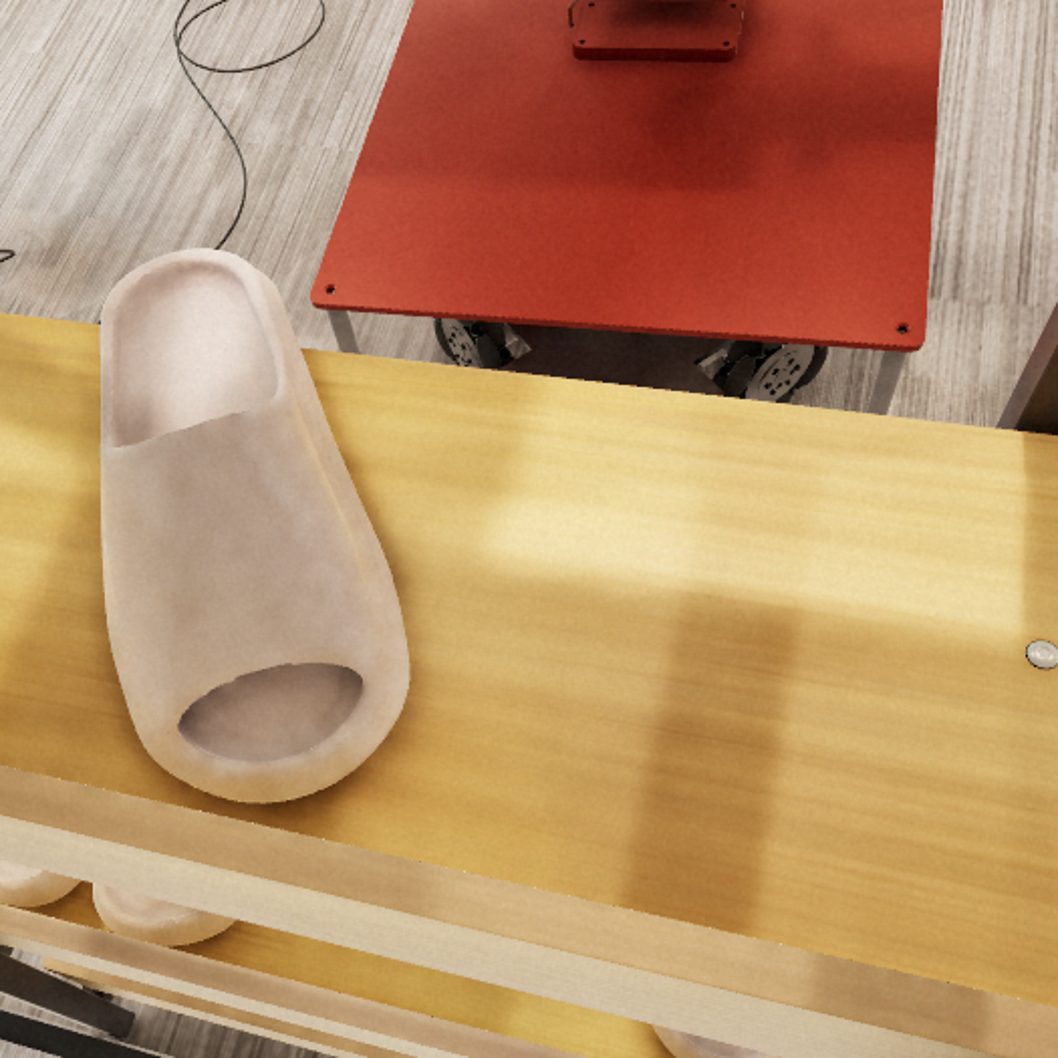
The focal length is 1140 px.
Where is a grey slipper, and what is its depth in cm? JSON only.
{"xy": [236, 555], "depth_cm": 40.3}
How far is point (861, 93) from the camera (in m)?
1.124
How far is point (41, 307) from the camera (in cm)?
153.4
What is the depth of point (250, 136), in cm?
163.1
